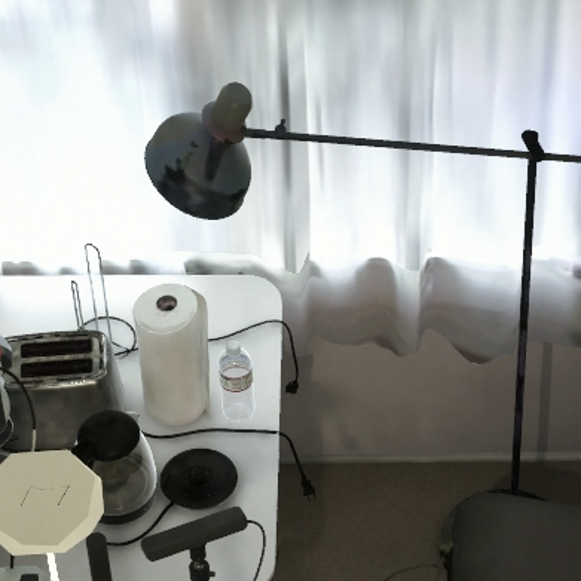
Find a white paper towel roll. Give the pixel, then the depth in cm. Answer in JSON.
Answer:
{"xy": [159, 321], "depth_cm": 438.1}

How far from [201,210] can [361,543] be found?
1.307 m

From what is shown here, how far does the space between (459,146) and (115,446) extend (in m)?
0.835

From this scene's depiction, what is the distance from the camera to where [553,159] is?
173.98 inches

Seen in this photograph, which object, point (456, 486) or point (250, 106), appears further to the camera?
point (456, 486)

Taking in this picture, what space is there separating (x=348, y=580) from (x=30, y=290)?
998 mm

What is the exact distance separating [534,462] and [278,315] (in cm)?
95.0

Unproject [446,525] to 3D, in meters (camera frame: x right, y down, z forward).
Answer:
(0.346, 0.521, 5.281)

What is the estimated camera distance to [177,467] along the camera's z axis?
447.8 centimetres

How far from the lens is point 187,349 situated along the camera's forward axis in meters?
4.431

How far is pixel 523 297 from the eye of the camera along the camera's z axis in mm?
4704

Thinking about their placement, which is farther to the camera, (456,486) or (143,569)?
(456,486)

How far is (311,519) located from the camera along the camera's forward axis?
17.503 feet

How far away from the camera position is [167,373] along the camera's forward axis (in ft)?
14.607

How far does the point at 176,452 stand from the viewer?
4528mm

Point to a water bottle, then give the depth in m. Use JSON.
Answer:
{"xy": [238, 366], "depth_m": 4.453}

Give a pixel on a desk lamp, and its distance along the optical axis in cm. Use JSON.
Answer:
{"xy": [211, 173], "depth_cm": 421.4}

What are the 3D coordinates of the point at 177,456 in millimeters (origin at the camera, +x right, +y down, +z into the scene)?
(-214, 315, 4495)

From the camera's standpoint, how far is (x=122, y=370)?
4.668m

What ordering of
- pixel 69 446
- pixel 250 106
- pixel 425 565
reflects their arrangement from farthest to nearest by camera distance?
pixel 425 565 > pixel 69 446 > pixel 250 106
